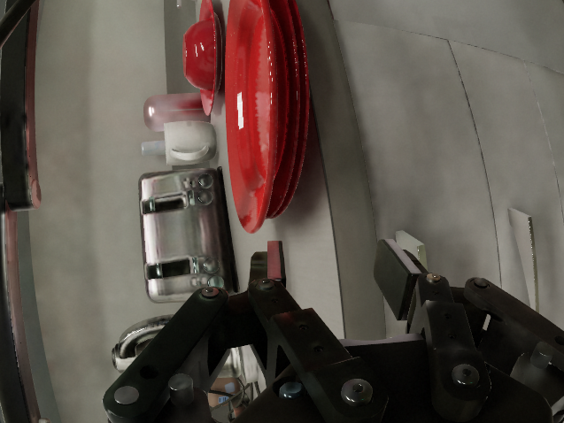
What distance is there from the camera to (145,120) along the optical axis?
76.9 cm

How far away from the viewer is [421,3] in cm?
37.9

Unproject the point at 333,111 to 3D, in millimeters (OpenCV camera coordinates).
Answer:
(43, -82, 283)

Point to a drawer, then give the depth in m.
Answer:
(542,251), 0.394 m

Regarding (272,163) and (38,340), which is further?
(38,340)

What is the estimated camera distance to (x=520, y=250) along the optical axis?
1.179ft

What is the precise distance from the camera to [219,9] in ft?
1.95

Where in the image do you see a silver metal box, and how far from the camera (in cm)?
(182, 264), 63.9 cm

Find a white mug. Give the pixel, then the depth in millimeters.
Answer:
[179, 145], 707 millimeters

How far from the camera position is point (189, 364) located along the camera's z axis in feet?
0.28

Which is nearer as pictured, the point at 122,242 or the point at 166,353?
the point at 166,353

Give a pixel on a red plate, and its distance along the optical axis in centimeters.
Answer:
[253, 155], 39.2 centimeters

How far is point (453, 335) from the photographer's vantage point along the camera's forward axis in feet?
0.28

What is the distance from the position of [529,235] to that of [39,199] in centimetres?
50.0

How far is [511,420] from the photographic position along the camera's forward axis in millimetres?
60

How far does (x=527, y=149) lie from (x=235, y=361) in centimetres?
59.5

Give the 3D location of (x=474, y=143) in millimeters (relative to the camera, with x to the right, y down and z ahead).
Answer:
(227, -75, 370)

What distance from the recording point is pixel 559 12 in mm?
552

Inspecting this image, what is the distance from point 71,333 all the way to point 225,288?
0.47m

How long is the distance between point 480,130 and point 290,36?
0.28 meters

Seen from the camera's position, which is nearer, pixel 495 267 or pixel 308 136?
pixel 308 136
